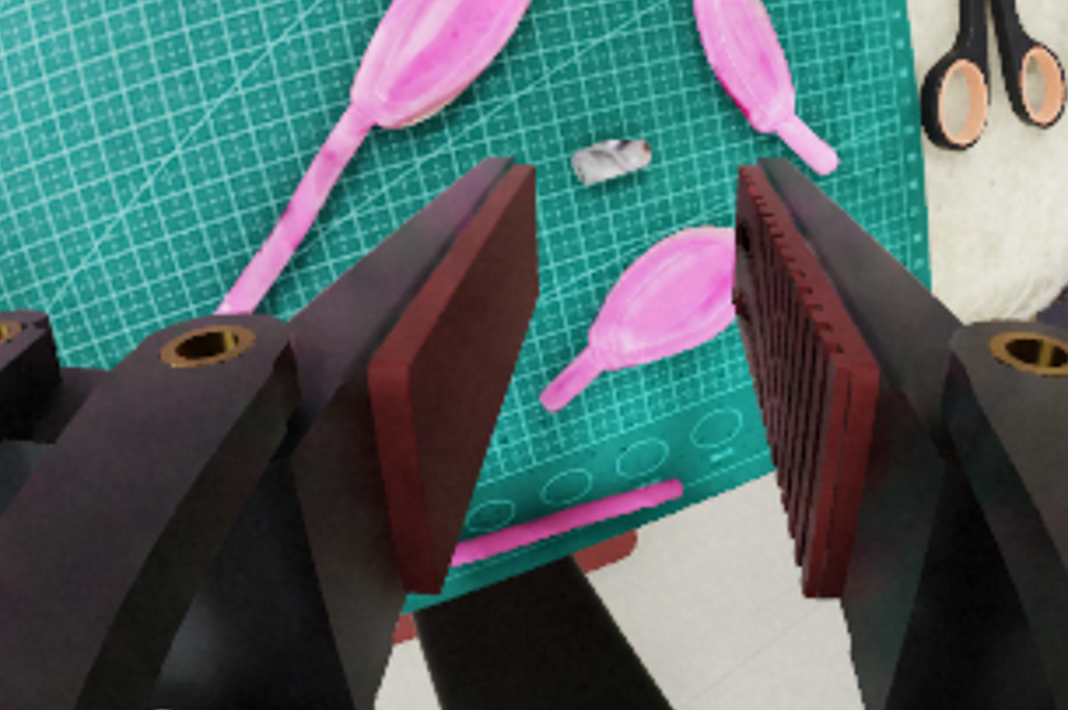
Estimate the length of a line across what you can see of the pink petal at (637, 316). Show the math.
True size ≈ 2.7 cm
Opposite edges: (615, 283), (663, 356)
Size in pixels = √((663 - 615)² + (356 - 283)²) = 87 px
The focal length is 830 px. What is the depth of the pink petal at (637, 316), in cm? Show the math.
Depth = focal length × true size / size in pixels = 830 × 2.7 / 87 = 25.8 cm
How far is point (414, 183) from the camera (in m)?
0.216
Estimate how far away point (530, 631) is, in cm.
62.6
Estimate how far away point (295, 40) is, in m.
0.192
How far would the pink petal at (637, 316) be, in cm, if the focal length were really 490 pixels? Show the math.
Depth = focal length × true size / size in pixels = 490 × 2.7 / 87 = 15.2 cm
